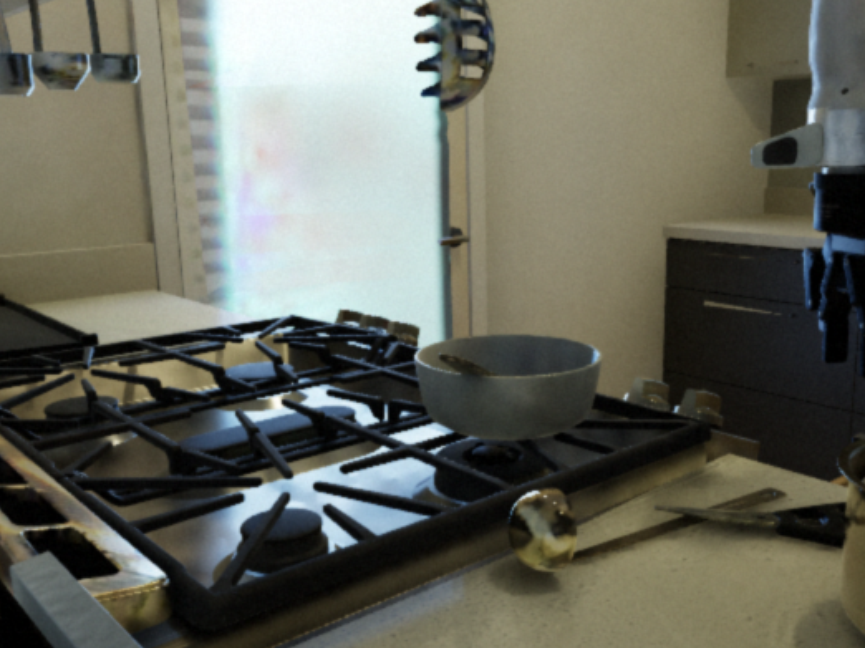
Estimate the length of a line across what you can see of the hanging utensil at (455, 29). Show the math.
Real span ~ 4.9 cm
Edges: (422, 29), (493, 29)
Span in pixels = 493 - 422 = 71 px
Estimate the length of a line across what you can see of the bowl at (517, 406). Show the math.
Real span ~ 16.2 cm
Edges: (419, 387), (596, 387)
Span in pixels = 596 - 419 = 177 px
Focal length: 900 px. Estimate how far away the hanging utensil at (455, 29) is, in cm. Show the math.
Depth = focal length * real span / span in pixels = 900 * 4.9 / 71 = 62.1 cm
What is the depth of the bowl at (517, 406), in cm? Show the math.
Depth = focal length * real span / span in pixels = 900 * 16.2 / 177 = 82.4 cm
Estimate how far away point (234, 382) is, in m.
1.028
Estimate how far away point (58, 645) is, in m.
0.410
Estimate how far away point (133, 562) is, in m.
0.569
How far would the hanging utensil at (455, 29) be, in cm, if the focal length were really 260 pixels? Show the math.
Depth = focal length * real span / span in pixels = 260 * 4.9 / 71 = 17.9 cm
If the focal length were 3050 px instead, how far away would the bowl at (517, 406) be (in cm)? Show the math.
Depth = focal length * real span / span in pixels = 3050 * 16.2 / 177 = 279.2 cm
